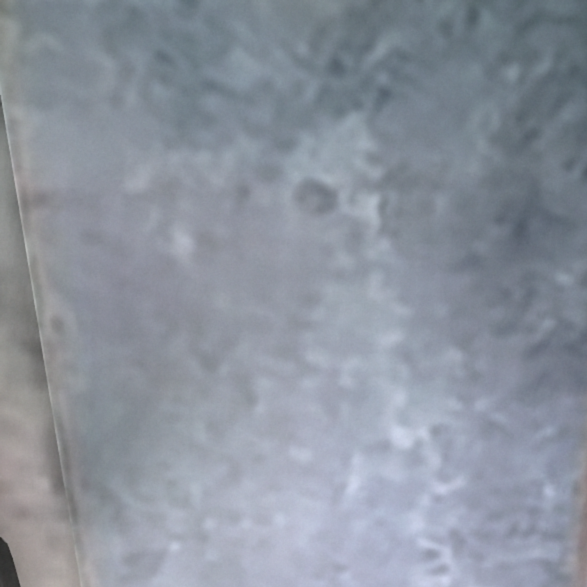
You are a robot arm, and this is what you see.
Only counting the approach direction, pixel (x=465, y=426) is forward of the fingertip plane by 1.4 cm.
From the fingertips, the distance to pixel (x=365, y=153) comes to 6.3 cm.
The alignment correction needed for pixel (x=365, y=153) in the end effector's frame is 0.7 cm right and 6.0 cm up.
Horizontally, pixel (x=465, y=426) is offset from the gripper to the right.
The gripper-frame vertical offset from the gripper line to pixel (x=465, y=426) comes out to 1.6 cm up.
